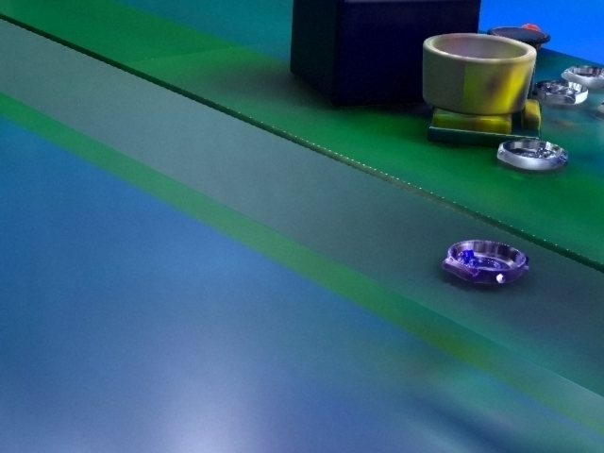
The depth of point (540, 277) is 0.726 metres.
The depth of point (349, 338) is 0.633 metres.
The depth of the dark teal square tray at (472, 129) is 0.929 metres.
The depth of point (122, 0) is 1.342 metres.
The depth of the round beige pot at (449, 82) is 0.923 metres.
The depth of point (308, 180) is 0.859 metres.
Comparing point (560, 159) and point (12, 13), the more distant object is point (12, 13).
From the lens, point (598, 141) is about 0.966 metres away.
